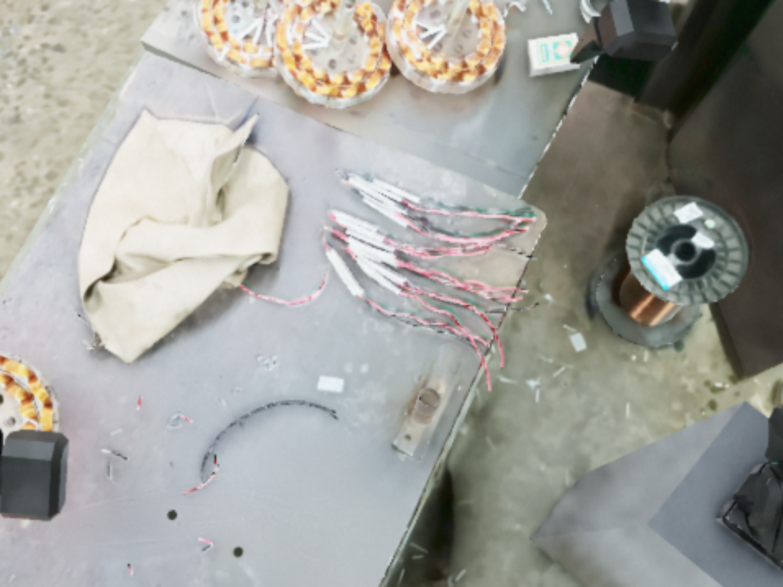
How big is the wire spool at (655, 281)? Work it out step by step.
Real size ≈ 27.9 cm
Edge pixels: (610, 327), (727, 210)
Size in the image = sqrt((727 - 610)^2 + (327 - 210)^2) = 165 px
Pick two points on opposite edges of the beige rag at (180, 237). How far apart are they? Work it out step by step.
Real size ≈ 19.3 cm
Edge pixels: (83, 235), (279, 241)
Size in the image = sqrt((279 - 83)^2 + (241 - 235)^2) = 196 px
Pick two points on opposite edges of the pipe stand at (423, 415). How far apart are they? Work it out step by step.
Real size ≈ 8.4 cm
Edge pixels: (406, 455), (445, 370)
Size in the image = sqrt((445 - 406)^2 + (455 - 370)^2) = 94 px
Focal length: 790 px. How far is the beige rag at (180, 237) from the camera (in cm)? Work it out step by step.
Distance = focal length * real size / size in the image = 790 * 19.3 / 196 = 77.8 cm
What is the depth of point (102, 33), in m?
1.946
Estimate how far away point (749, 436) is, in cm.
67.3
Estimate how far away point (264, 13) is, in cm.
81.5
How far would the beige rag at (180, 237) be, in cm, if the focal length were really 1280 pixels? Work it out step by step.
Distance = focal length * real size / size in the image = 1280 * 19.3 / 196 = 126.0 cm
